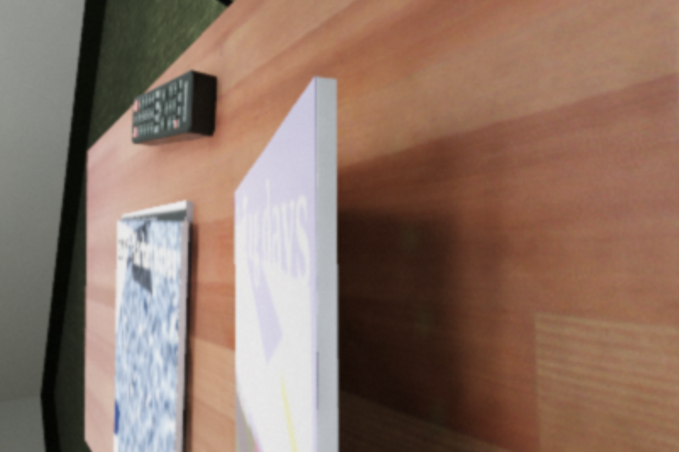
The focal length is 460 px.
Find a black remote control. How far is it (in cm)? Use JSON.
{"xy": [175, 122], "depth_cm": 33.6}
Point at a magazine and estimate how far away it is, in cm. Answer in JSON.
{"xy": [141, 435], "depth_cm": 42.0}
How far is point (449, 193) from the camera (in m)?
0.163
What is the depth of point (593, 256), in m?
0.125
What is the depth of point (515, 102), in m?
0.144
